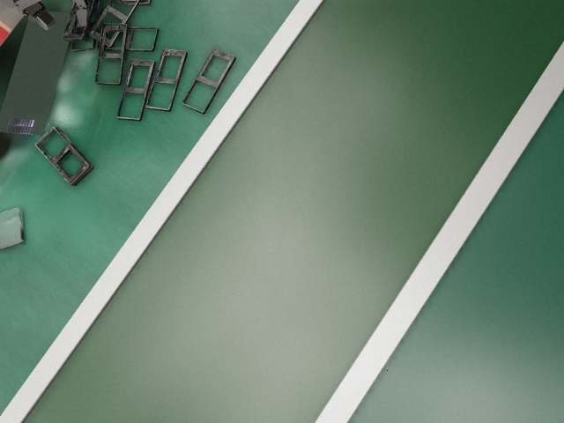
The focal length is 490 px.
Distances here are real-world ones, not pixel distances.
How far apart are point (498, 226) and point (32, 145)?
2.864ft

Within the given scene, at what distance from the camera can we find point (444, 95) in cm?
82.7

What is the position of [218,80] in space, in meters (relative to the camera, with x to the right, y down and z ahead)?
(-0.119, -0.245, 0.914)

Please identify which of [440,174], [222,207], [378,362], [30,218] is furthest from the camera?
[30,218]

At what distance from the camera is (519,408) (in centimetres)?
69.1

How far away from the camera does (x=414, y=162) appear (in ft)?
2.656

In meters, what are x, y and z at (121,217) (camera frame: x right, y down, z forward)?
(-0.294, 0.010, 0.893)

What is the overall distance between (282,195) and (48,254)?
1.476 ft

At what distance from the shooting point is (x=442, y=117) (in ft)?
2.685

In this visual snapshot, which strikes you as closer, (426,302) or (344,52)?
(426,302)

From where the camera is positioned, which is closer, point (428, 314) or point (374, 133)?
point (428, 314)

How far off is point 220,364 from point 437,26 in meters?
0.687

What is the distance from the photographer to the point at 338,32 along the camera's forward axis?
897 millimetres

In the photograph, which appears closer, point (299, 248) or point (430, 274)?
point (430, 274)

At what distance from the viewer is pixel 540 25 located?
822 mm

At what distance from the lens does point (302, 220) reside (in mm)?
825

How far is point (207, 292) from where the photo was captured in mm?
829

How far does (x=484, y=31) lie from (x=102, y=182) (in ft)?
2.412

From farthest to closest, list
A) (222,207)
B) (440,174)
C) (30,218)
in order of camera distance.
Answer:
(30,218)
(222,207)
(440,174)

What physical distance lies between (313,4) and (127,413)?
0.790 meters

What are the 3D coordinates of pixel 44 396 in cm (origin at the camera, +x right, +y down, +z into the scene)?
(-41.0, 31.8, 84.3)

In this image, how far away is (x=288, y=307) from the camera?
31.28 inches

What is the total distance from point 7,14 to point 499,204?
43.16 inches
